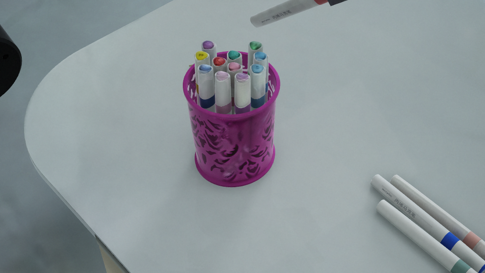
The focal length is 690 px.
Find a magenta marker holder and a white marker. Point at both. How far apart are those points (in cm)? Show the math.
Magenta marker holder: pixel (235, 149), depth ≈ 61.1 cm
White marker: pixel (268, 15), depth ≈ 59.6 cm
Offset across the image ≈ 11.9 cm
Depth offset = 61.1 - 59.6 = 1.5 cm
Straight-line distance = √(offset across the image² + depth offset²) = √(11.9² + 1.5²) = 12.0 cm
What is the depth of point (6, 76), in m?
0.48
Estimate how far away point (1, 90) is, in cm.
48.4
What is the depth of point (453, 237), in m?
0.59
